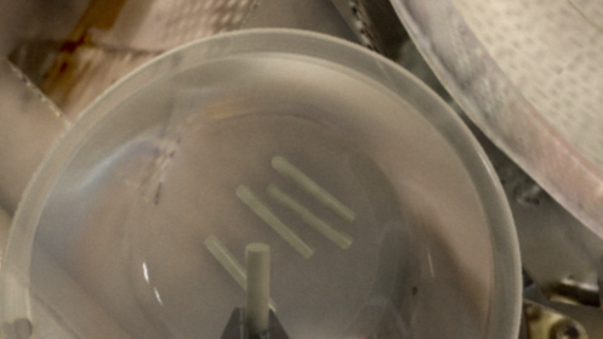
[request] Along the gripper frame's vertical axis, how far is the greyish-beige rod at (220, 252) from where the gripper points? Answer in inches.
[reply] The gripper should go 1in down.
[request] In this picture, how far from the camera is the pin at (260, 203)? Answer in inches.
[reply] 8in from the camera.
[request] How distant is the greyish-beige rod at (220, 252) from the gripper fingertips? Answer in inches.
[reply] About 3in from the greyish-beige rod at (220, 252).
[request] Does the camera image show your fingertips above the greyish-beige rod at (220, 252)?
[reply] No.
